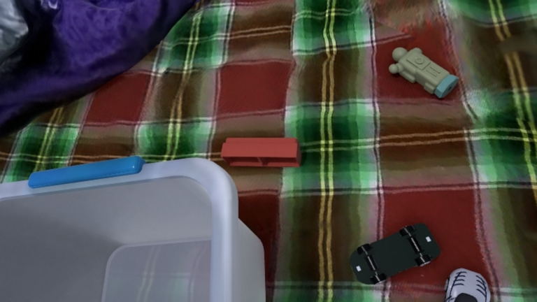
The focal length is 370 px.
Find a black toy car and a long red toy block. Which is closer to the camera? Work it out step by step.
Black toy car: pixel (380, 256), depth ~ 26.5 cm
Long red toy block: pixel (270, 152), depth ~ 31.2 cm
Compare the depths: 26.5 < 31.2
Closer: black toy car
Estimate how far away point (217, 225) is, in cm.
17.9
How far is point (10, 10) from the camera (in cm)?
35.8
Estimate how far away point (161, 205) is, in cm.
23.8
